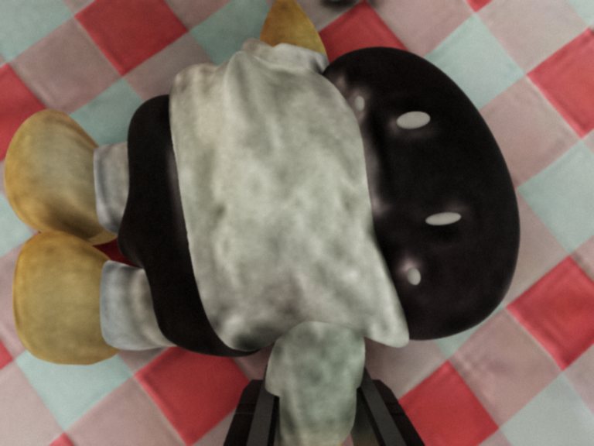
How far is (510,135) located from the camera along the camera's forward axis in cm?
10.5

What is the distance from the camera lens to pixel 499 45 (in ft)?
0.352

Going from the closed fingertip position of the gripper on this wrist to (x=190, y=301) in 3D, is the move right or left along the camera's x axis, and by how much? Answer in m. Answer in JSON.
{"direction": "left", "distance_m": 0.040}

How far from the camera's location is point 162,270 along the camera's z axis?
0.065m

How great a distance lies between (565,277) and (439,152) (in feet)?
0.358

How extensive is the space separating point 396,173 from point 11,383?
7.49 inches

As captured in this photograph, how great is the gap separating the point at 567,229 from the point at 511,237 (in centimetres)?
7.9

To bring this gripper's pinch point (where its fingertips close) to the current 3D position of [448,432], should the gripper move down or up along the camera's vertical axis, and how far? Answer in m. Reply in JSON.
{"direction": "down", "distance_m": 0.033}

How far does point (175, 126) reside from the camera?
0.069 metres

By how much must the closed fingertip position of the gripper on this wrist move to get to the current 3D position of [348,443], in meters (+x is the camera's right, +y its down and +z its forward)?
(0.017, 0.037, 0.021)

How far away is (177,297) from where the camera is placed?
0.212 ft

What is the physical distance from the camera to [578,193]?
10.4 cm

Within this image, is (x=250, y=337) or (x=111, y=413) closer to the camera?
(x=250, y=337)

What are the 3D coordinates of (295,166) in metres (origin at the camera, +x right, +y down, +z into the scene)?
(-0.001, -0.016, 0.061)

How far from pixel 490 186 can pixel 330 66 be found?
0.065 m

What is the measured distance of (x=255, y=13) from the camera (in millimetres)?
108

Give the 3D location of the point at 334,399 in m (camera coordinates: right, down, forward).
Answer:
(0.012, 0.054, 0.065)

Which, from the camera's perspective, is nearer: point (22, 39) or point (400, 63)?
point (400, 63)

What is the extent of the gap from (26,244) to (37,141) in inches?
1.37

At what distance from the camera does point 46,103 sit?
0.105 meters

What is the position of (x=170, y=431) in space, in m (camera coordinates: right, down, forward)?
(-0.059, 0.097, 0.099)

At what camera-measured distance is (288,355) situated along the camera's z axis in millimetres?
66

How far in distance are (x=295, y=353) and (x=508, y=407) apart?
0.115 meters

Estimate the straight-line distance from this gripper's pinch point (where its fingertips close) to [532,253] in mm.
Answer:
121

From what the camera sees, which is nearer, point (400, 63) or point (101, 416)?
point (400, 63)
